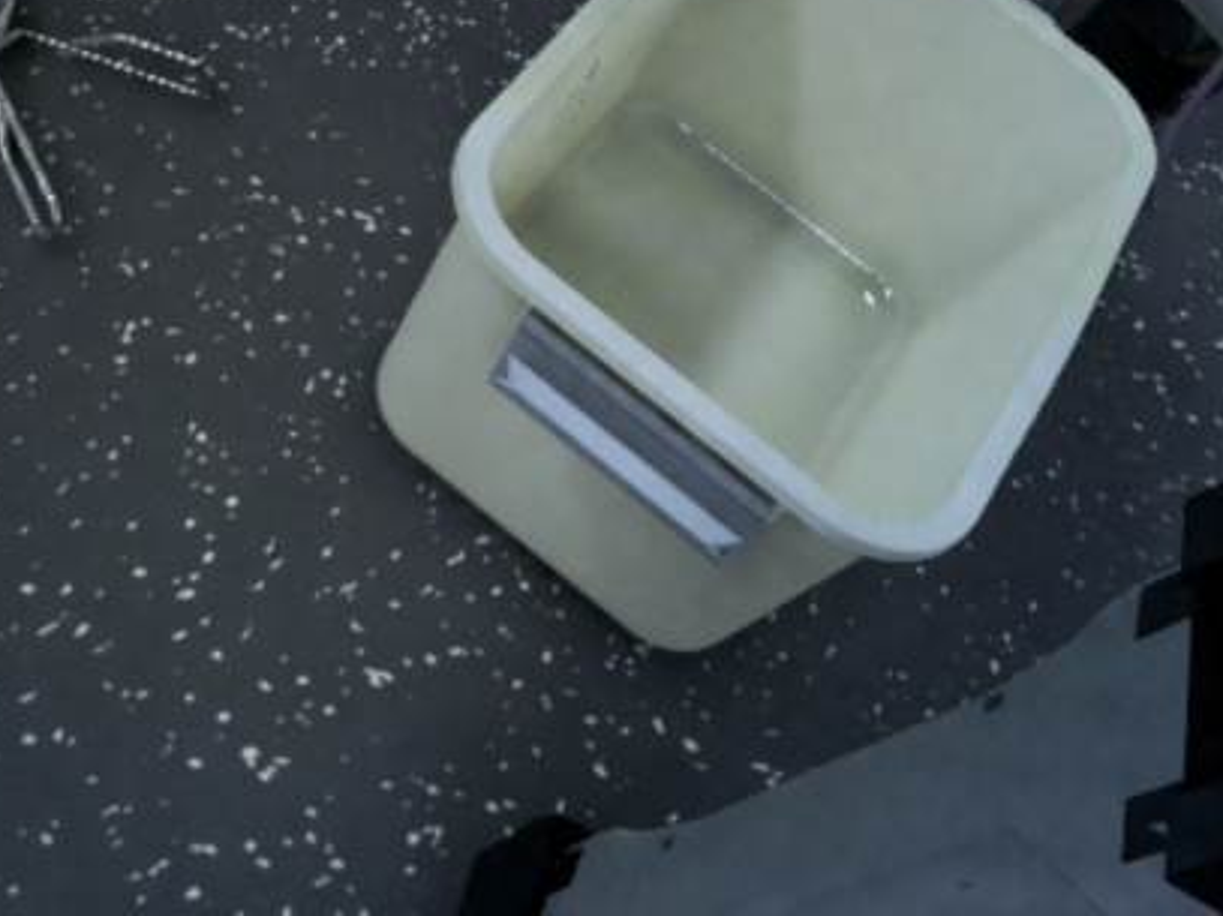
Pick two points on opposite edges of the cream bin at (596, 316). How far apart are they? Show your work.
True span ≈ 19.9 cm
Opposite edges: (526, 67), (1009, 463)
Span in the image = sqrt((1009 - 526)^2 + (463 - 67)^2) = 625 px
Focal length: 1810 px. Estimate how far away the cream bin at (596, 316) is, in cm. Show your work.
Depth = focal length * true span / span in the image = 1810 * 19.9 / 625 = 57.6 cm
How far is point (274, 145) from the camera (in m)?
0.734
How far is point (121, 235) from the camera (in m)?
0.684
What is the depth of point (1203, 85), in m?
0.789
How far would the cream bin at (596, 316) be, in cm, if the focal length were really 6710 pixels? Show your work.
Depth = focal length * true span / span in the image = 6710 * 19.9 / 625 = 213.6 cm
